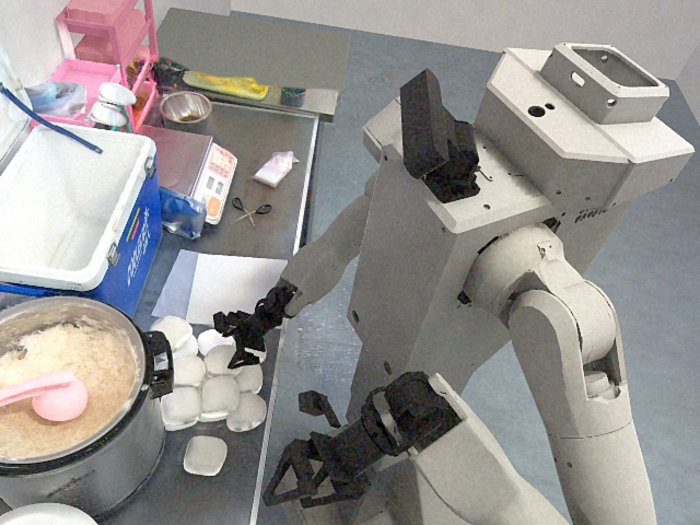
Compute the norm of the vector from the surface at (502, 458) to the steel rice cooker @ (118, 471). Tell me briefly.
approx 0.811 m
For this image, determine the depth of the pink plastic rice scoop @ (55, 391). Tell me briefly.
The camera is 1.168 m from the pink plastic rice scoop @ (55, 391).
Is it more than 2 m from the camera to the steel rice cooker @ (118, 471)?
no
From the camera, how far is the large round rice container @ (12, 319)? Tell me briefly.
Looks like 1.216 m.
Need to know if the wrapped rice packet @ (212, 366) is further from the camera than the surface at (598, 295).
yes
